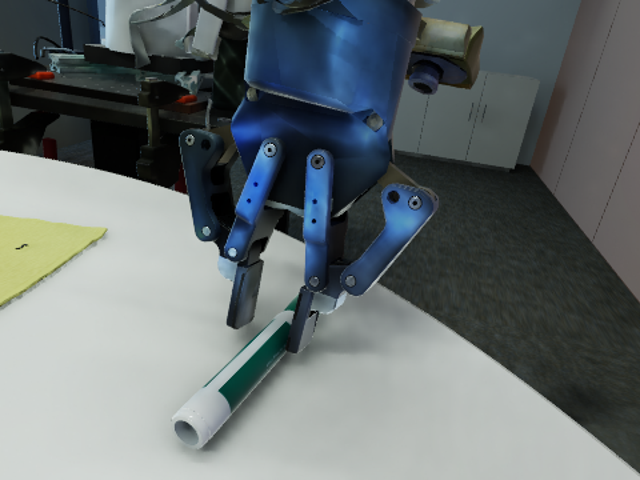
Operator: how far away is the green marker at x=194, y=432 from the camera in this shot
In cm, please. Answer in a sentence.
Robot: From the lens, the green marker at x=194, y=432 is about 19.5 centimeters away.
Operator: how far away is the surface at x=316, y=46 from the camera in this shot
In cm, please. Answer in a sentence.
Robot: From the lens, the surface at x=316, y=46 is about 17.9 centimeters away.
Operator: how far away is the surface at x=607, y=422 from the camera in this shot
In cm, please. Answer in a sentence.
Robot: From the lens, the surface at x=607, y=422 is about 124.7 centimeters away.
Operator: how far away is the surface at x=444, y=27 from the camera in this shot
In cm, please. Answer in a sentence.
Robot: From the lens, the surface at x=444, y=27 is about 24.6 centimeters away.
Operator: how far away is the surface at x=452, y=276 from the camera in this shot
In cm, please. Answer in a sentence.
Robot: From the lens, the surface at x=452, y=276 is about 193.8 centimeters away.
